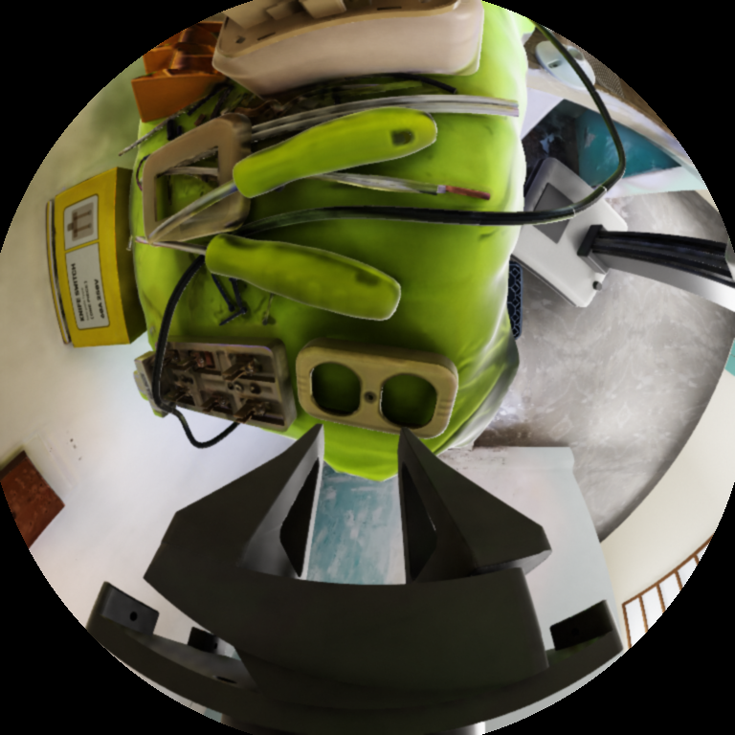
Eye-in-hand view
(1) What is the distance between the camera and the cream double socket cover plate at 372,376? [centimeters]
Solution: 12.9 cm
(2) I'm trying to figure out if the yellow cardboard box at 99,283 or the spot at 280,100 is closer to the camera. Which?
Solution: the spot at 280,100
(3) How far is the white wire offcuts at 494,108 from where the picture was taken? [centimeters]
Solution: 6.7 cm
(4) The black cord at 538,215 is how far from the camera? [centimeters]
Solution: 8.5 cm
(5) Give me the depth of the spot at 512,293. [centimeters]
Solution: 88.3 cm
